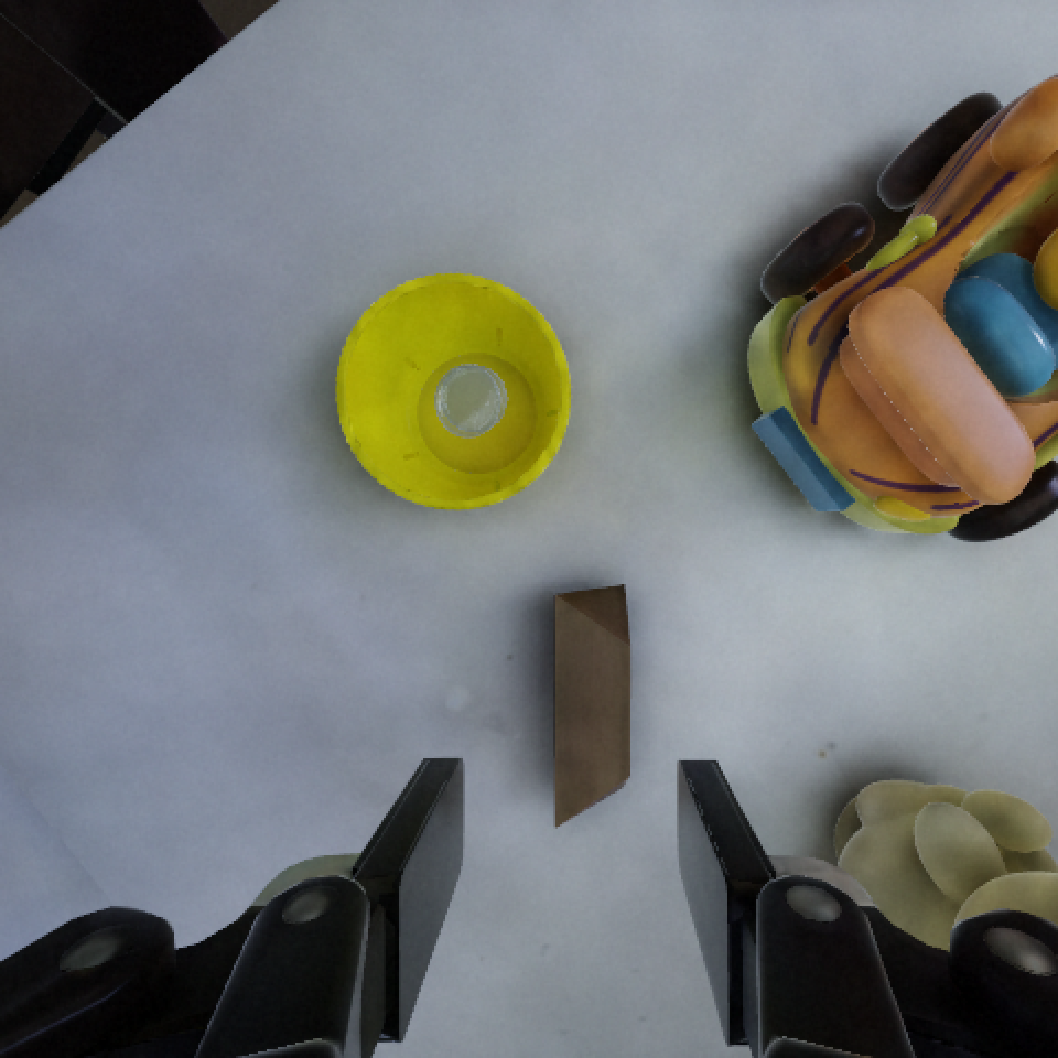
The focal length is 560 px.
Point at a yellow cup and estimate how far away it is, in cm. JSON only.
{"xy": [532, 364], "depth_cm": 16.6}
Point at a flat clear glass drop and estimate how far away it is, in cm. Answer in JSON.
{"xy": [474, 411], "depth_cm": 15.5}
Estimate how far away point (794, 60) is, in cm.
16.8
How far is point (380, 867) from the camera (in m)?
0.072
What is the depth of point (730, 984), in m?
0.069
